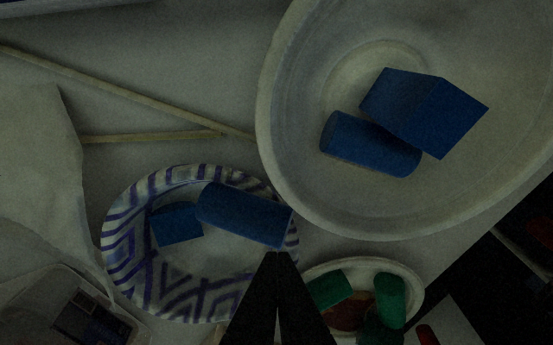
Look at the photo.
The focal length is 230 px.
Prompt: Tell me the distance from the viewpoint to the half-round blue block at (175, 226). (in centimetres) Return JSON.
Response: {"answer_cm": 18.6}

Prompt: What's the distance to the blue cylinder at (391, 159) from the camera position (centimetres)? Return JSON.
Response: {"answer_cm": 14.5}

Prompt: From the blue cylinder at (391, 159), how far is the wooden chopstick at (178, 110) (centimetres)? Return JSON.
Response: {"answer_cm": 14.9}

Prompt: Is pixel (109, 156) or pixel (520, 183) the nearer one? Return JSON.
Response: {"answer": "pixel (520, 183)"}

